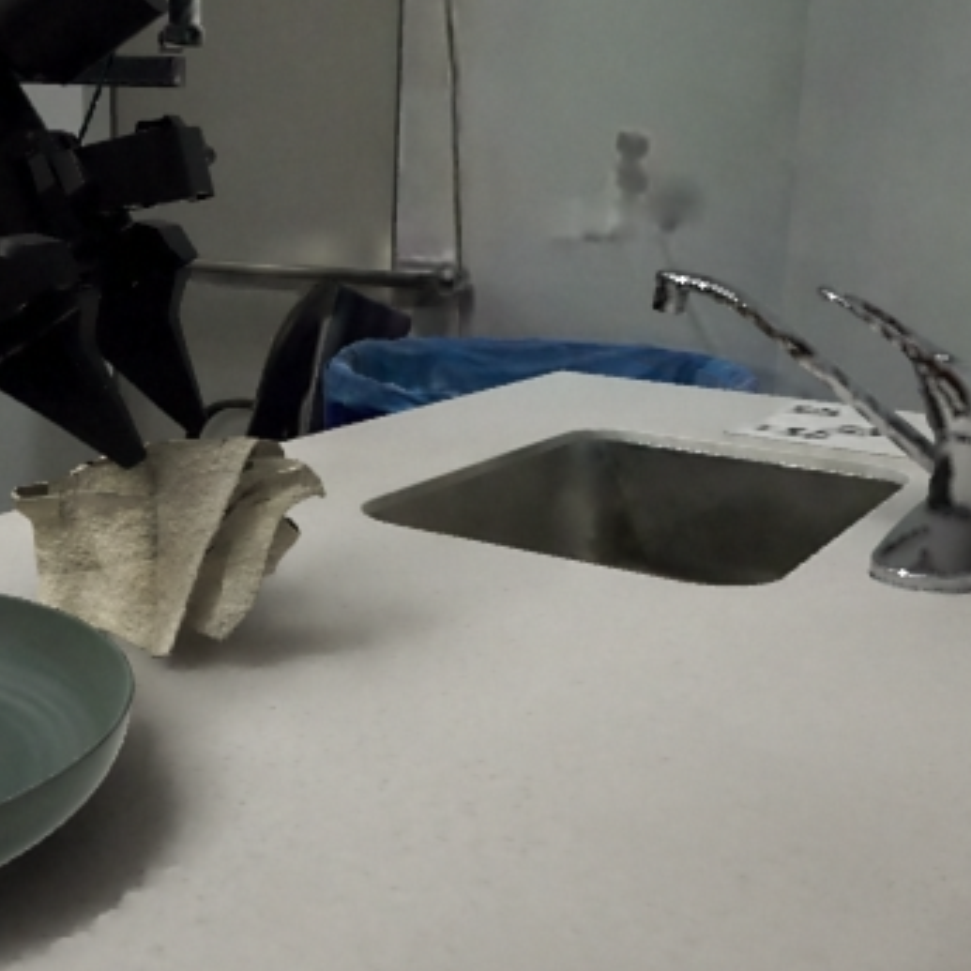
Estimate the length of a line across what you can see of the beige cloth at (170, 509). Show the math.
Real size ≈ 9.1 cm
Edges: (152, 441), (205, 636)
Apparent size = √((205 - 152)² + (636 - 441)²) = 202 px
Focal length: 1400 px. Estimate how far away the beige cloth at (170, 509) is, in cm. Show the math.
Distance = focal length · real size / apparent size = 1400 · 9.1 / 202 = 63.1 cm
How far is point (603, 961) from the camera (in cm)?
38.8
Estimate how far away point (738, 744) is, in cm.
53.5
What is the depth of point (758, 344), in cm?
195.3
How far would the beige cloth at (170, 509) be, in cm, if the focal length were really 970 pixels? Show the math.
Distance = focal length · real size / apparent size = 970 · 9.1 / 202 = 43.7 cm
